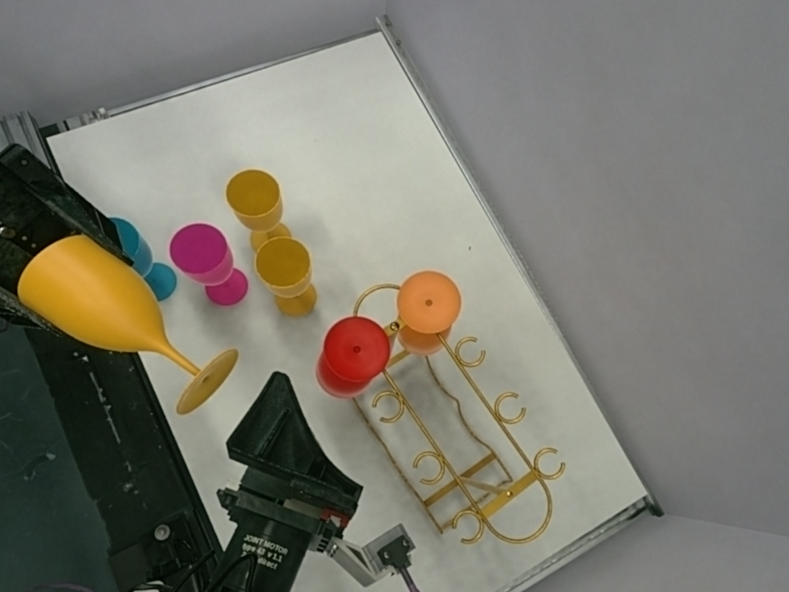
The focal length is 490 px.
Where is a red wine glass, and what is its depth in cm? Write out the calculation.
Location: (344, 370)
Edges: (323, 343), (380, 372)
Size in pixels = √((380 − 323)² + (372 − 343)²) = 64 px
Physical size ≈ 7.1 cm
Depth = focal length × physical size / size in pixels = 490 × 7.1 / 64 = 54.4 cm
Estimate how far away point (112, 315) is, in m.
0.41
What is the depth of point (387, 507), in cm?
83.5
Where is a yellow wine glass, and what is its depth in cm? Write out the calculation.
Location: (109, 317)
Edges: (107, 349), (150, 289)
Size in pixels = √((150 − 107)² + (349 − 289)²) = 74 px
Physical size ≈ 6.4 cm
Depth = focal length × physical size / size in pixels = 490 × 6.4 / 74 = 42.4 cm
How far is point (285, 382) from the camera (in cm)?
38.7
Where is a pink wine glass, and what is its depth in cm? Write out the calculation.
Location: (203, 253)
Edges: (194, 281), (228, 245)
Size in pixels = √((228 − 194)² + (281 − 245)²) = 50 px
Physical size ≈ 7.8 cm
Depth = focal length × physical size / size in pixels = 490 × 7.8 / 50 = 76.4 cm
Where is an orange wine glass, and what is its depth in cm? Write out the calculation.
Location: (423, 301)
Edges: (398, 313), (459, 313)
Size in pixels = 459 − 398 = 61 px
Physical size ≈ 7.1 cm
Depth = focal length × physical size / size in pixels = 490 × 7.1 / 61 = 57.0 cm
